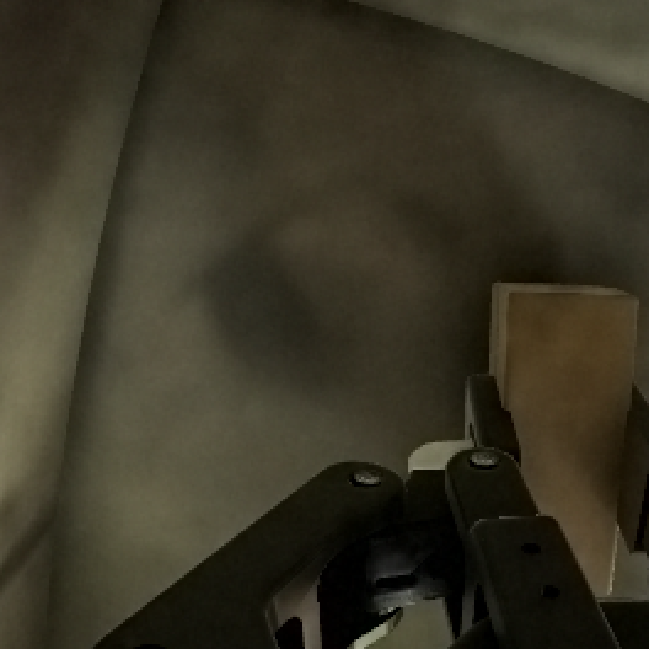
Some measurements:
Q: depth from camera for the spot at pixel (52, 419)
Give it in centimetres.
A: ~18 cm
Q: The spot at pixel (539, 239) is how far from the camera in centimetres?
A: ~17 cm
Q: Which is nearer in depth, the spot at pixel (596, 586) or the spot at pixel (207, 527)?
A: the spot at pixel (596, 586)
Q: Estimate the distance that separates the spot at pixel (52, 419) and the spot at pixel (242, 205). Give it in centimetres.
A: ~7 cm
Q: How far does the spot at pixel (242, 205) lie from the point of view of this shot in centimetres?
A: ~17 cm
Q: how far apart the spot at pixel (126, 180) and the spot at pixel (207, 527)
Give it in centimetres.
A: ~9 cm
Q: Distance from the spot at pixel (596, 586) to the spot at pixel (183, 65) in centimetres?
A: ~14 cm
